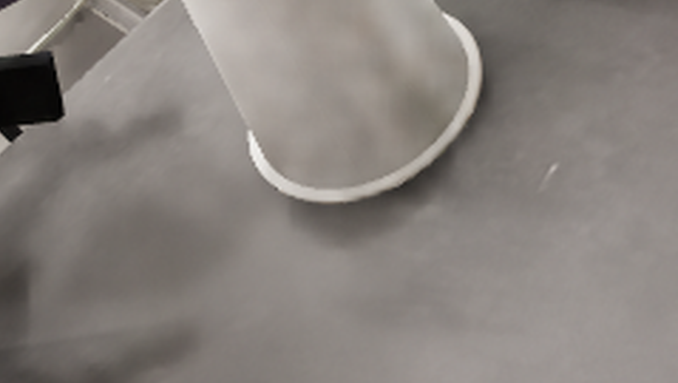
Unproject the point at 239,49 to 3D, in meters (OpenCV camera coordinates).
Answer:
(-0.029, -0.041, 0.499)

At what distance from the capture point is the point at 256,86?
50.9 cm

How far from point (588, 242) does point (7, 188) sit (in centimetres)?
21.9

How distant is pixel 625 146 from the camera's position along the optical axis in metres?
0.505

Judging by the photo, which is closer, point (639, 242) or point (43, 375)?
point (639, 242)

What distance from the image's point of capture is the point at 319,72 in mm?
500

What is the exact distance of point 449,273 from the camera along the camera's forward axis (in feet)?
1.648

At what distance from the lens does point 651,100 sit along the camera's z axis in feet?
1.678

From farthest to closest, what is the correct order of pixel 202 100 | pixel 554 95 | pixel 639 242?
pixel 202 100 > pixel 554 95 > pixel 639 242

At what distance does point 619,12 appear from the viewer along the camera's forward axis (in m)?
0.538

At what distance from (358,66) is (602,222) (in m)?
0.083

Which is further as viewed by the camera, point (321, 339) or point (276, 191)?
point (276, 191)

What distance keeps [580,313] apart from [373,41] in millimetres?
99

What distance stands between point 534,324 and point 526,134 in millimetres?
69

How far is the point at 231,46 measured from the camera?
50.0 centimetres

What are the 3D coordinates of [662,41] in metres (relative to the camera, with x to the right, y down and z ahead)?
(0.098, -0.045, 0.524)

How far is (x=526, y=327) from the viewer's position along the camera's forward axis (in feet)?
1.575

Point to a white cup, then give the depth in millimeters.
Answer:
(327,123), 513 millimeters
